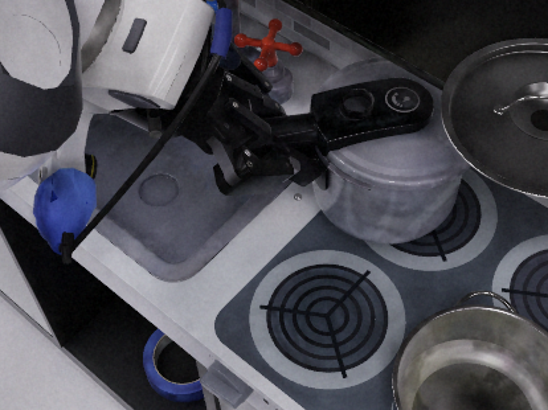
Q1. Depth to the silver metal pot located at column 437, row 381, please.
A1. 639 mm

Q2. Depth to the silver metal utensil located at column 490, row 114, please.
A2. 503 mm

Q3. Depth to pixel column 389, row 218, please.
A3. 663 mm

Q4. Depth to pixel column 456, row 409, please.
A4. 626 mm

Q5. Depth to pixel column 184, row 189, please.
A5. 831 mm

Q6. Depth to pixel column 302, row 90, please.
A6. 806 mm

Q7. I need to know if pixel column 532, row 85 is closer than 200 mm to the camera. (Y/N)
A7. N

Q8. Can you estimate how far pixel column 414, row 148 is from the silver metal pot located at column 437, row 381?
A8. 168 mm

